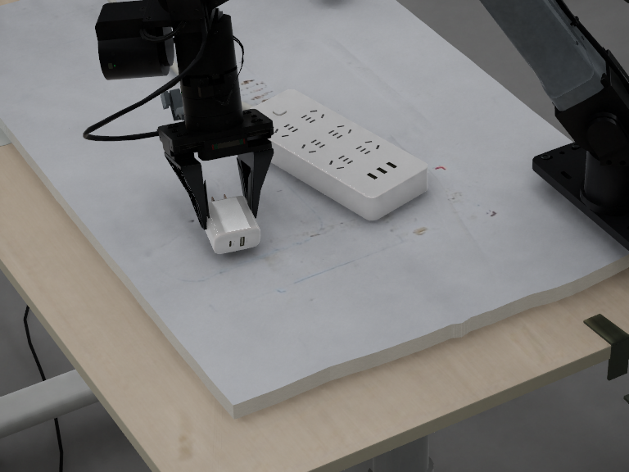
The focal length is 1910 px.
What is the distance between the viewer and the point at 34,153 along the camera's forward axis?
204.7 centimetres

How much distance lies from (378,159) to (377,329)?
0.790 ft

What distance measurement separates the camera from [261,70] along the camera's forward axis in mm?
2170

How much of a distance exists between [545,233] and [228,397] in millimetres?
390

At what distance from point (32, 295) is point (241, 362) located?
0.247m

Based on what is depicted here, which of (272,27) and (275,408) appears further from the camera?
(272,27)

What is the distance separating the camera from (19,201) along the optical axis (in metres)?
2.006

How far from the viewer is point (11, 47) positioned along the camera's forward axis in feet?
7.305

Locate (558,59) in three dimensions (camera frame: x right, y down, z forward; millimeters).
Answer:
(228, -165, 1789)

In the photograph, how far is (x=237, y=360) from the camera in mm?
1763

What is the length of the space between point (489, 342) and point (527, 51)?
27.5cm

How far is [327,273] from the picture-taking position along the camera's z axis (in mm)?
1865

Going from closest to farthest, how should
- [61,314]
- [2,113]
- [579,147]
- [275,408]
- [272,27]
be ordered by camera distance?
1. [275,408]
2. [61,314]
3. [579,147]
4. [2,113]
5. [272,27]

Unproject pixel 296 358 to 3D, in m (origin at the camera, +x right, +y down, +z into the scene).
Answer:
(-0.016, 0.113, 1.763)

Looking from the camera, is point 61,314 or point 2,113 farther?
point 2,113

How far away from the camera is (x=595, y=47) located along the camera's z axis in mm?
1802

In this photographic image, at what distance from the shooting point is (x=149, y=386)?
1763mm

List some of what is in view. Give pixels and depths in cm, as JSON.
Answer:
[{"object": "white usb charger plug", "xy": [234, 229], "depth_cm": 187.0}, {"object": "white power strip", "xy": [382, 176], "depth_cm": 194.2}]
